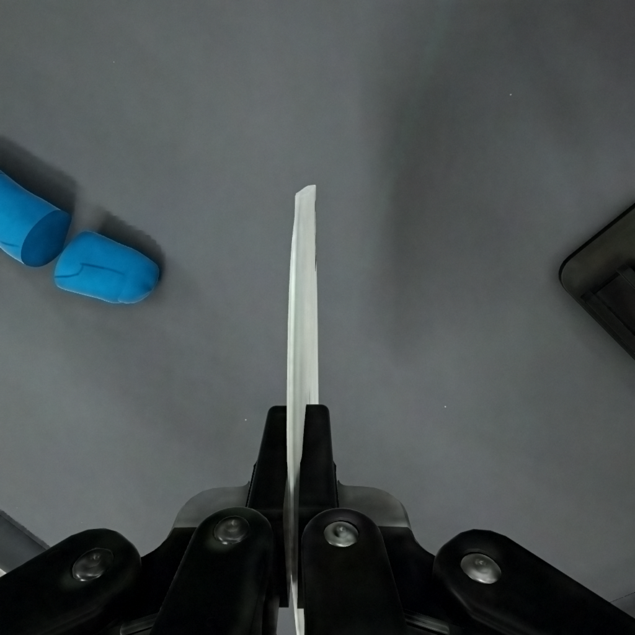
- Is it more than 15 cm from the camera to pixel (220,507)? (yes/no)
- No.
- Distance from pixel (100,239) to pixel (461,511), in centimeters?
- 23.4 cm.
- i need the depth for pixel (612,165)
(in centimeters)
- 17.5 cm.
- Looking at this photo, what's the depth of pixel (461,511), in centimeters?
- 25.2 cm.
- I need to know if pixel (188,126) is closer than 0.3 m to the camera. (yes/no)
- Yes.
